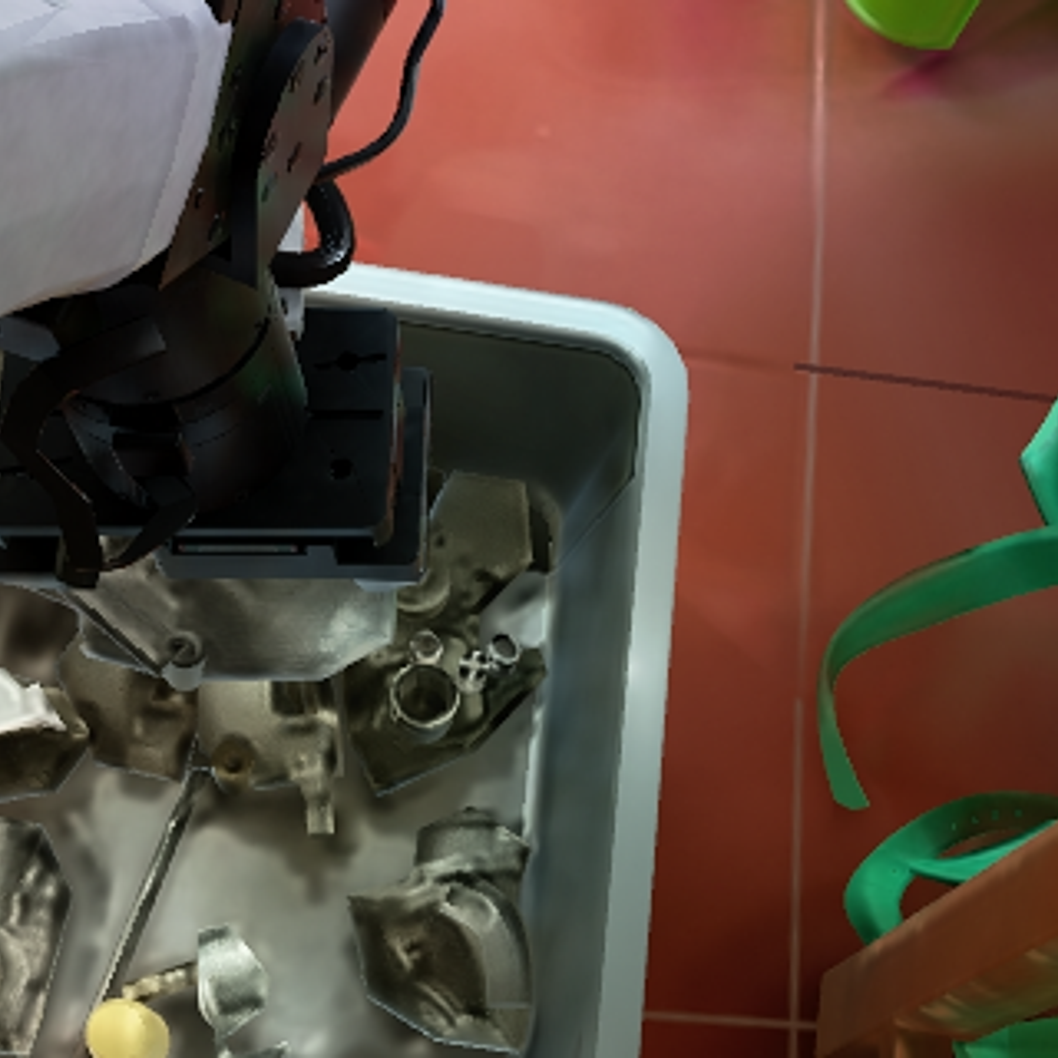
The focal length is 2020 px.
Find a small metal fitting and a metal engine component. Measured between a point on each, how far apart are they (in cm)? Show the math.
Small metal fitting: pixel (226, 986), depth ≈ 76.8 cm
Metal engine component: pixel (457, 963), depth ≈ 77.1 cm
Difference in the image plane ≈ 8.8 cm
Depth difference = 77.1 − 76.8 = 0.3 cm
Straight-line distance = √(difference in the image plane² + depth difference²) = √(8.8² + 0.3²) = 8.8 cm
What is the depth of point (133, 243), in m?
0.332
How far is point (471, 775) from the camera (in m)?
0.848
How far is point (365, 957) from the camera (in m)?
0.779
